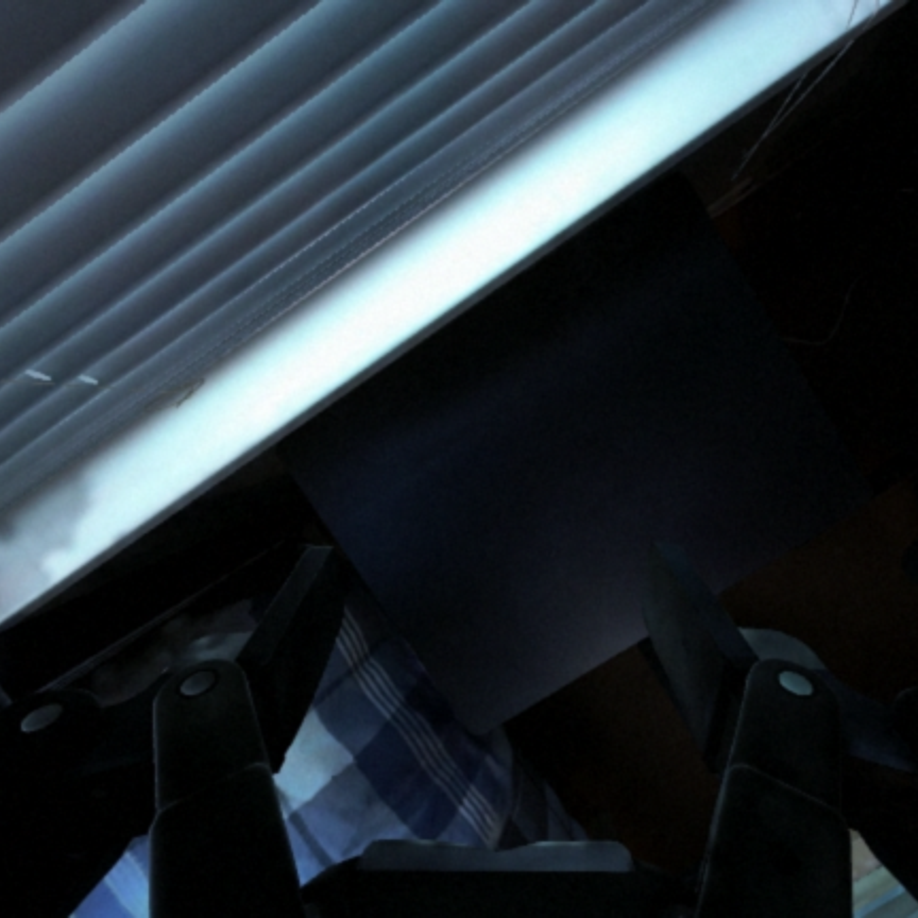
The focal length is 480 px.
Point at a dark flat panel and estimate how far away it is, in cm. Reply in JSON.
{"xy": [494, 528], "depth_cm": 49.0}
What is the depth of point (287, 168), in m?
0.15
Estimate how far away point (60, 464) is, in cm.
23.7
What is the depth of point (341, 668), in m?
0.59
